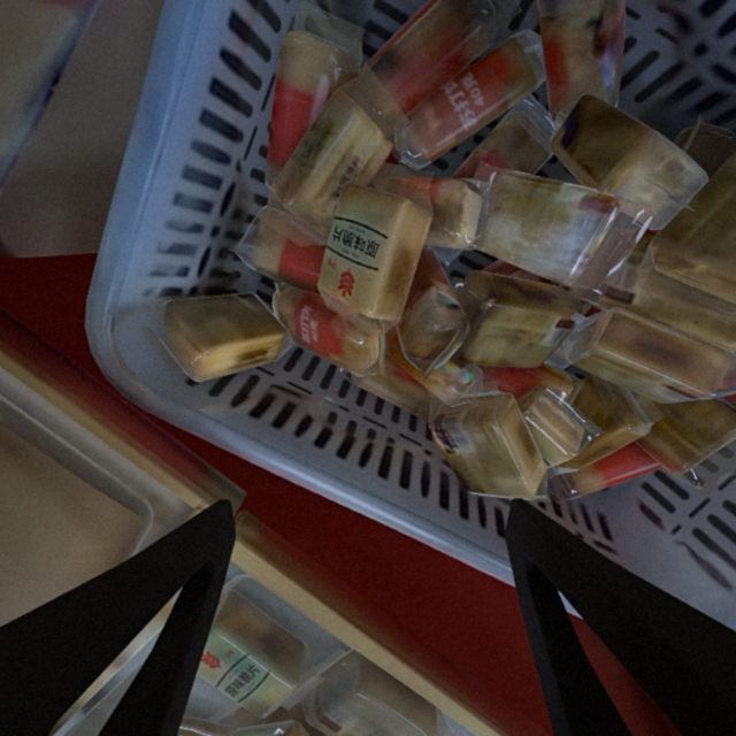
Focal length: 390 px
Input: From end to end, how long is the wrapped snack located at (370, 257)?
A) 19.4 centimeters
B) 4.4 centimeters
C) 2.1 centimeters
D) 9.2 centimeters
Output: D
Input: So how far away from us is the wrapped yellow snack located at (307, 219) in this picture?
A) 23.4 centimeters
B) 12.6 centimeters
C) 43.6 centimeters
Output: A
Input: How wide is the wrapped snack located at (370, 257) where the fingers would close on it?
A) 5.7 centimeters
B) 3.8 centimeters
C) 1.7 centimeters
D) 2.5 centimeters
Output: A
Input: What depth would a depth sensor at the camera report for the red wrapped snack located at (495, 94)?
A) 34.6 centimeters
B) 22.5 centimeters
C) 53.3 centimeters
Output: B
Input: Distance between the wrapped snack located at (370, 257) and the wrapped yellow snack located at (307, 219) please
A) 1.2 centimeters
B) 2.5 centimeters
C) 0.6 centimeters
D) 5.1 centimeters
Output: D
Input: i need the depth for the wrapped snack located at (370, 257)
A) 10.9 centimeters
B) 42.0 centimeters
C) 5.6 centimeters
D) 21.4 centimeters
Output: D
